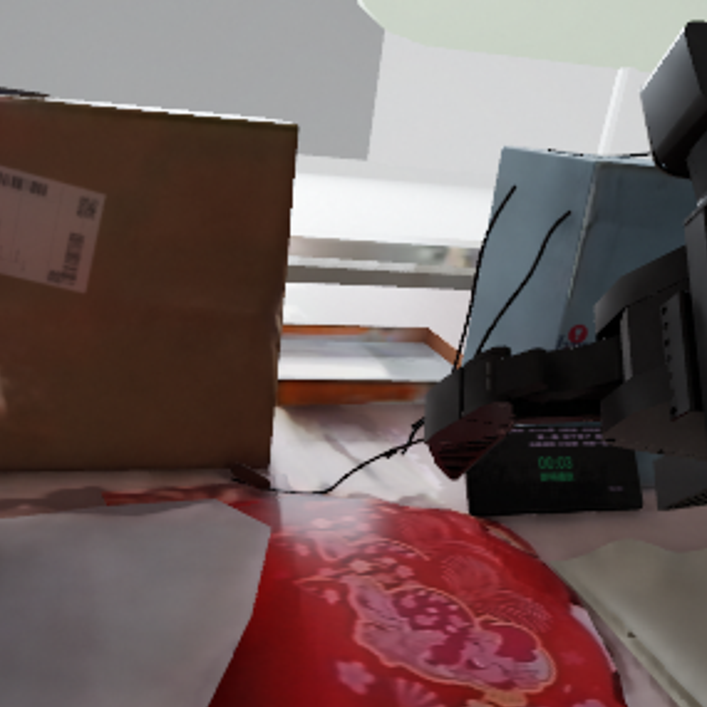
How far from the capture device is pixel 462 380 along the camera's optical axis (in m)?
0.313

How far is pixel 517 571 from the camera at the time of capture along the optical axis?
19.64 inches

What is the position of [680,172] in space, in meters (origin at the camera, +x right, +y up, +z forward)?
(0.115, 0.063, 0.275)

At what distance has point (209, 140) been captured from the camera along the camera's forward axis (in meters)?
0.510

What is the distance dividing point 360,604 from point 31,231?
33.1 cm

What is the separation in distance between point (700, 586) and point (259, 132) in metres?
0.434

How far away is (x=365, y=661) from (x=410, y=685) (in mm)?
28

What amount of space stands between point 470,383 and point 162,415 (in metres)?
0.326

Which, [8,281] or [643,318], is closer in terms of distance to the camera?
[643,318]

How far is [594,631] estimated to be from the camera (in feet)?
1.471

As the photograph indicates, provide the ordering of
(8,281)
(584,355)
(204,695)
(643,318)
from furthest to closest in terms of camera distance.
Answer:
(8,281), (204,695), (584,355), (643,318)

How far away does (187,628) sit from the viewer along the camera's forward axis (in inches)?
15.12

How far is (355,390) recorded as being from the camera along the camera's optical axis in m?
0.758

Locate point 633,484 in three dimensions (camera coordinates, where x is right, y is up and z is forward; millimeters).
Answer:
(229, -109, 618)

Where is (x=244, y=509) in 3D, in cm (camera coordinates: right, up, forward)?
(-8.1, -11.5, 52.9)

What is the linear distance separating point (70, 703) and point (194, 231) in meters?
0.321

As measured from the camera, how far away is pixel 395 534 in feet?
1.717

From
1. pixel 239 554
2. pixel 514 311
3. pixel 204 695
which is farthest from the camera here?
pixel 514 311

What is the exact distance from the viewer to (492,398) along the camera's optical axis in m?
0.290

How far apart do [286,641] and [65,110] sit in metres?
0.362

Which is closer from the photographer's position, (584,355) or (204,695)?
(584,355)

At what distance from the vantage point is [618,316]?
0.276 metres

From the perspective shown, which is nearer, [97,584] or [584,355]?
[584,355]
